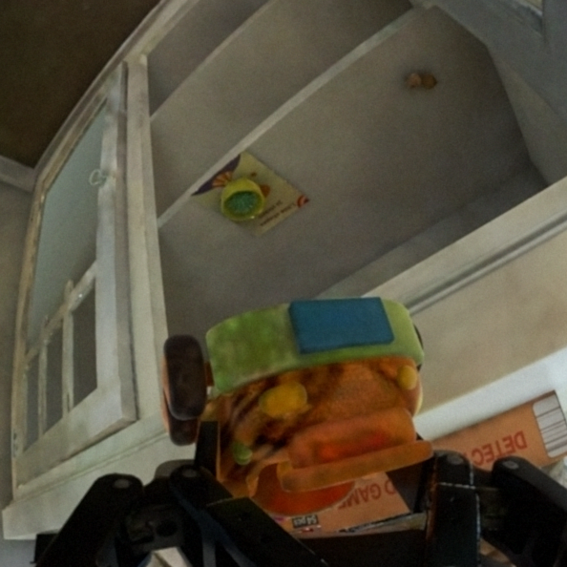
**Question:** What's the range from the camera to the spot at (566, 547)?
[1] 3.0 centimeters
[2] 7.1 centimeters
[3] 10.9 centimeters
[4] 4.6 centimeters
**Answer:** [2] 7.1 centimeters

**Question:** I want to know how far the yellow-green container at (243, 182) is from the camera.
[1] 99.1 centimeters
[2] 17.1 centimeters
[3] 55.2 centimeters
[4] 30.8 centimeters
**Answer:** [3] 55.2 centimeters

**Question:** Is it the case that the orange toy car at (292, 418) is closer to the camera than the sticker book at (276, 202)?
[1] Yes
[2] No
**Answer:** [1] Yes

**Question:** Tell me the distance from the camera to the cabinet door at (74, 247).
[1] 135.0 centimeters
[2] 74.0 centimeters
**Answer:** [2] 74.0 centimeters

